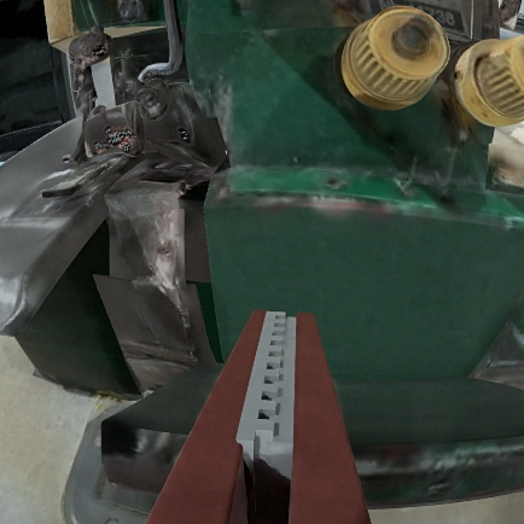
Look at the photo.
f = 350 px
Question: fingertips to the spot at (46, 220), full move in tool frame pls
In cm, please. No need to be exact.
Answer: left by 8 cm; up by 3 cm; forward by 2 cm

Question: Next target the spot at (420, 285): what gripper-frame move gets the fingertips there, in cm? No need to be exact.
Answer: right by 5 cm; up by 0 cm; forward by 5 cm

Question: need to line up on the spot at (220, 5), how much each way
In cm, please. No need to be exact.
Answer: left by 2 cm; up by 10 cm

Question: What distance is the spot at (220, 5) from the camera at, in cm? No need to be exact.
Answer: approximately 9 cm

